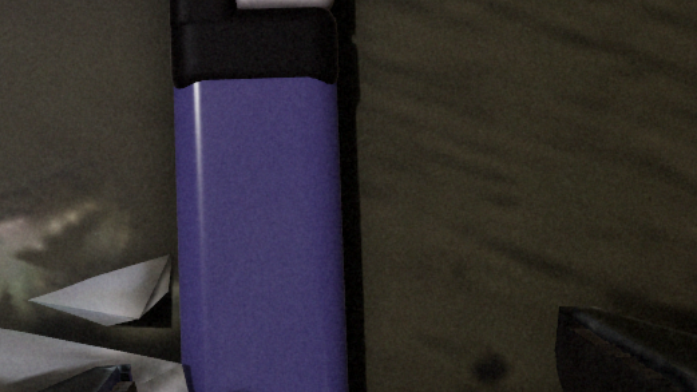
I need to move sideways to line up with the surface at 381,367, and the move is one centimetre right.
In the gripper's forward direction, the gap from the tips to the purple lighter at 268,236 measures three centimetres.
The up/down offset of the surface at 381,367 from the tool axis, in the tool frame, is two centimetres down.
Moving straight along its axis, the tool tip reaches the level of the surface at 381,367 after three centimetres.
